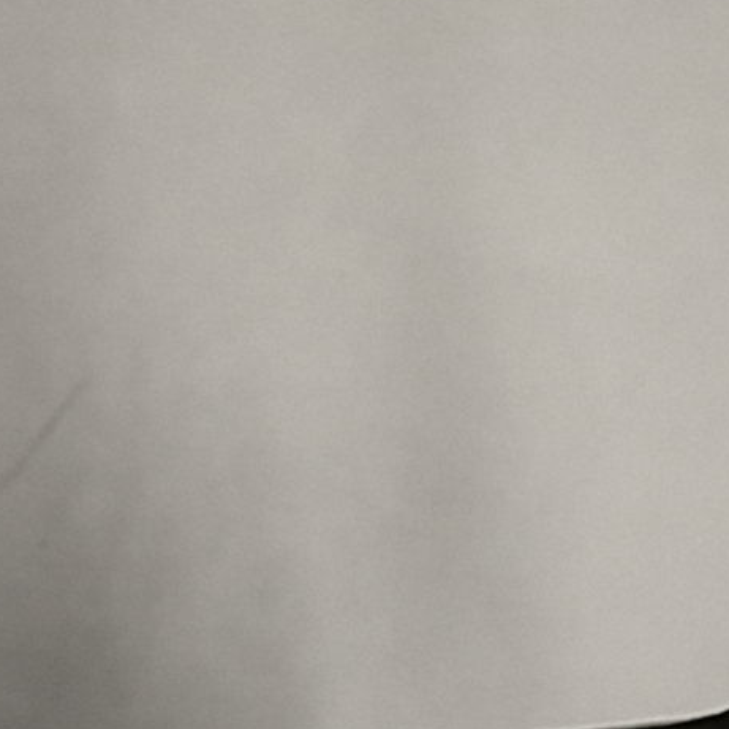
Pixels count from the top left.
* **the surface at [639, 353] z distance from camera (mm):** 343
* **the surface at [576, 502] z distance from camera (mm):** 336
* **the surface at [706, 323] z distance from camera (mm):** 345
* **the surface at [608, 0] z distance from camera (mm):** 360
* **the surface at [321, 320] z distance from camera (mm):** 342
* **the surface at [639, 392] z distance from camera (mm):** 341
